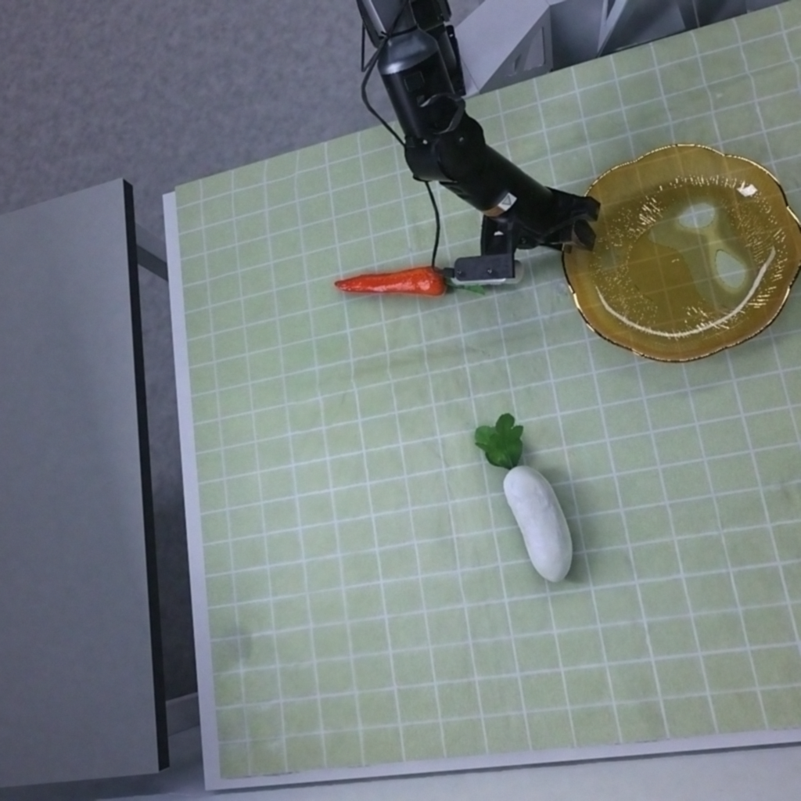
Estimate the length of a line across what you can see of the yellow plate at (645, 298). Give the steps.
Real size ≈ 24.3 cm
Edges: (573, 296), (791, 209)
Size in pixels = sqrt((791 - 573)^2 + (296 - 209)^2) = 235 px
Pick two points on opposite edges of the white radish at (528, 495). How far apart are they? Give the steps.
Real size ≈ 17.2 cm
Edges: (495, 426), (566, 574)
Size in pixels = sqrt((566 - 495)^2 + (574 - 426)^2) = 164 px
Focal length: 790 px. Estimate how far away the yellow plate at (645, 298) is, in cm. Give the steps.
Distance from the camera = focal length * real size / size in pixels = 790 * 24.3 / 235 = 81.7 cm
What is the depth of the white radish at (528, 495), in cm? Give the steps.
Distance from the camera = focal length * real size / size in pixels = 790 * 17.2 / 164 = 82.9 cm
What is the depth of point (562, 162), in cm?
95.9
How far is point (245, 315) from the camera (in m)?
1.05
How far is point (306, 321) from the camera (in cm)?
102.1
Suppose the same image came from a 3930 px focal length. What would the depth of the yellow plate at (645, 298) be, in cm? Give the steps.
Distance from the camera = focal length * real size / size in pixels = 3930 * 24.3 / 235 = 406.4 cm
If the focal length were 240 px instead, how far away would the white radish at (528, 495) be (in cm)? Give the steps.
Distance from the camera = focal length * real size / size in pixels = 240 * 17.2 / 164 = 25.2 cm
